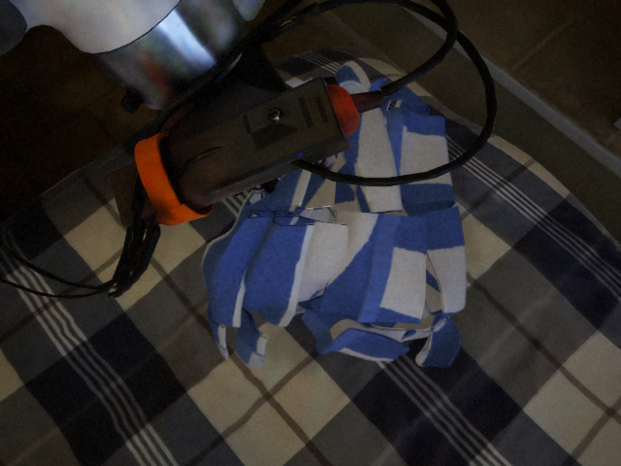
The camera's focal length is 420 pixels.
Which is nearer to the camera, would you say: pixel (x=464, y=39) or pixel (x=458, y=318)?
pixel (x=464, y=39)

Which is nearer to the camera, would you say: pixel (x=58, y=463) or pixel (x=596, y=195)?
pixel (x=58, y=463)

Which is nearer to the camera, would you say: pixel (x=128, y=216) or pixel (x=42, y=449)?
pixel (x=128, y=216)

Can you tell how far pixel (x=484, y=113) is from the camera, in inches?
51.4

